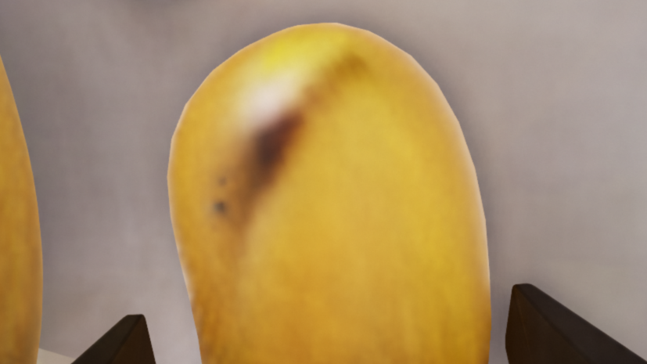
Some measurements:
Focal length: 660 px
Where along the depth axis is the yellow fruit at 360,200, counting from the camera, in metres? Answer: 0.082 metres
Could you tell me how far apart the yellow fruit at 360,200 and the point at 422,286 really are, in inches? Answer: 0.5 inches
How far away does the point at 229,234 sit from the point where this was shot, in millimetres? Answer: 87 millimetres
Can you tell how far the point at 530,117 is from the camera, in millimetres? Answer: 114 millimetres
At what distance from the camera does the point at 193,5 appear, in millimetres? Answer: 126 millimetres
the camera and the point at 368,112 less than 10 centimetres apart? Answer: yes
